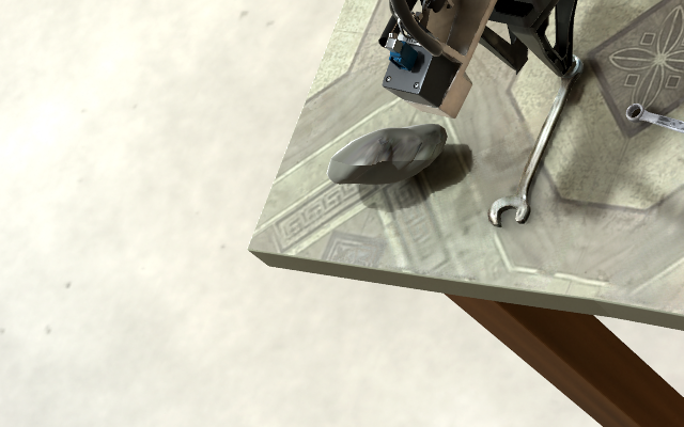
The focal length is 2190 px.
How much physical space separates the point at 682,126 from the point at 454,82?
0.17 meters

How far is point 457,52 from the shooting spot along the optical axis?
130.2 centimetres

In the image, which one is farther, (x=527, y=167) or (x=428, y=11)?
(x=527, y=167)

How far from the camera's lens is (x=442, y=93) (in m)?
1.31

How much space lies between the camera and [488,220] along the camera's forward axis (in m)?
1.43

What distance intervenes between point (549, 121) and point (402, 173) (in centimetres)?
10.4

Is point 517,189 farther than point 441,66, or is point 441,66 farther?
point 517,189

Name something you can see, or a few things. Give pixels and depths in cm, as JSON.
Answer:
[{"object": "silver combination wrench", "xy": [644, 115], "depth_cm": 140.1}]

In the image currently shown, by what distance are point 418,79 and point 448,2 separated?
5.1 cm

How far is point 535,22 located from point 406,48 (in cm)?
9.2

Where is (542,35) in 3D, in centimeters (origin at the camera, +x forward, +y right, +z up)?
(134.5, 12.3, 10.9)

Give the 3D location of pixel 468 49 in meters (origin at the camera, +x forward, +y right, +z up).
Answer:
(1.309, 0.076, 0.098)

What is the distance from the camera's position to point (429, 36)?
1.23 meters

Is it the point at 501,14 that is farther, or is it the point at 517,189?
the point at 517,189

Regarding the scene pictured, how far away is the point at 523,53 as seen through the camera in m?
1.41

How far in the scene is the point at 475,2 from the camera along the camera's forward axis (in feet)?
4.31

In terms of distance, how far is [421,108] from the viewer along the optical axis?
52.29 inches

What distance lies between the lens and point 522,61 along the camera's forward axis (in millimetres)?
1415
